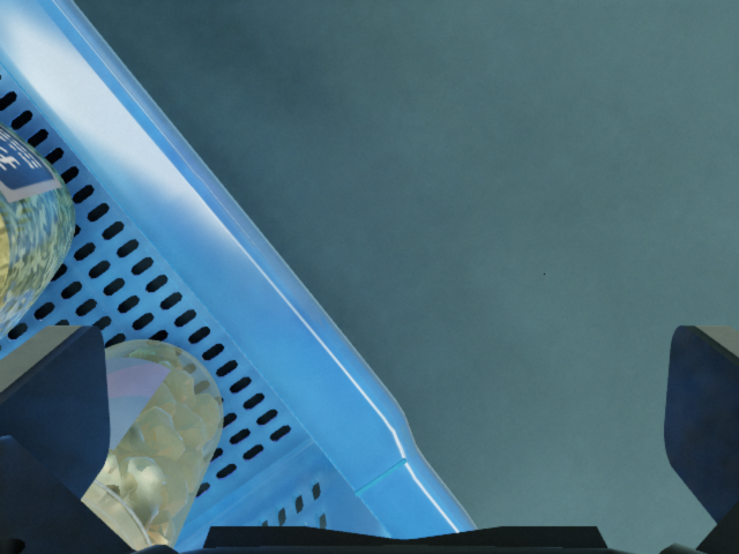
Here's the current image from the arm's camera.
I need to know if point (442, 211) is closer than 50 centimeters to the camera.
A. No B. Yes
B. Yes
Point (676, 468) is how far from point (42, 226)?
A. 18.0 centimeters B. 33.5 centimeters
A. 18.0 centimeters
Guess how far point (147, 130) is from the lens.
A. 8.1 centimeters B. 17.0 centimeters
B. 17.0 centimeters
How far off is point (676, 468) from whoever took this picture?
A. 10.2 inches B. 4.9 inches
B. 4.9 inches
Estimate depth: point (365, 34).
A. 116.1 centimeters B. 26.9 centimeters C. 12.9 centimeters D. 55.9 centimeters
B. 26.9 centimeters
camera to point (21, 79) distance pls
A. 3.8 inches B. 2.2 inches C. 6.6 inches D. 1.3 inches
C. 6.6 inches
